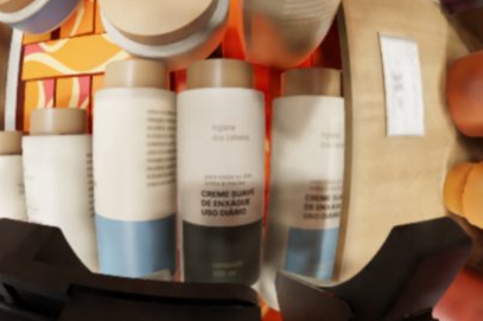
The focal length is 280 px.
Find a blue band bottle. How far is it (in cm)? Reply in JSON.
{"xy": [143, 137], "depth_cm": 15.9}
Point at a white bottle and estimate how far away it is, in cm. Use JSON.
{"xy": [224, 191], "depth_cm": 15.3}
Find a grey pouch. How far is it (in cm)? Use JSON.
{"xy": [291, 13], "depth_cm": 11.1}
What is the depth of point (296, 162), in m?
0.157
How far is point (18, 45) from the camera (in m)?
0.223
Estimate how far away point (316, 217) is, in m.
0.150
